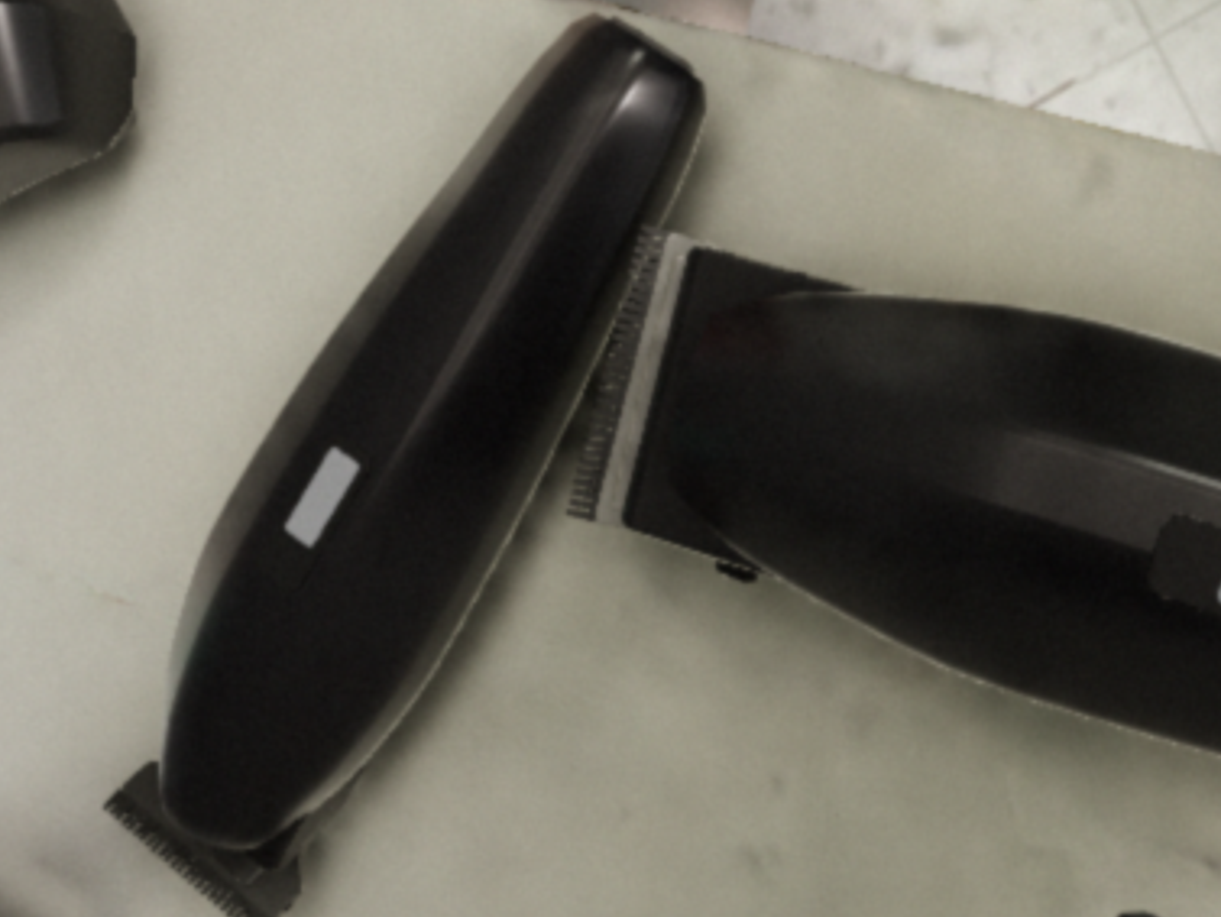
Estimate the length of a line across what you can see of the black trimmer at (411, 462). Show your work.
Actual size ≈ 4.1 cm
Edges: (292, 392), (514, 524)
Apparent size = √((514 - 292)² + (524 - 392)²) = 258 px
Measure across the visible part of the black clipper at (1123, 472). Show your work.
Actual size ≈ 4.8 cm
Edges: (1056, 709), (1162, 337)
Apparent size = √((1162 - 1056)² + (709 - 337)²) = 387 px
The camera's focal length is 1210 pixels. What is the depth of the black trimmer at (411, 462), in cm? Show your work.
Depth = focal length × actual size / apparent size = 1210 × 4.1 / 258 = 19.2 cm
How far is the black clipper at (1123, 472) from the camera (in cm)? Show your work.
Depth = focal length × actual size / apparent size = 1210 × 4.8 / 387 = 15.0 cm
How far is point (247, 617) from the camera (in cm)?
18.8
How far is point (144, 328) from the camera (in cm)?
23.1
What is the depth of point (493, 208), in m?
0.175
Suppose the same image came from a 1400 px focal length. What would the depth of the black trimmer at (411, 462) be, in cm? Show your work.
Depth = focal length × actual size / apparent size = 1400 × 4.1 / 258 = 22.2 cm
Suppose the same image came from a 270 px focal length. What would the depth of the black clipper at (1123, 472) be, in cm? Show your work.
Depth = focal length × actual size / apparent size = 270 × 4.8 / 387 = 3.3 cm
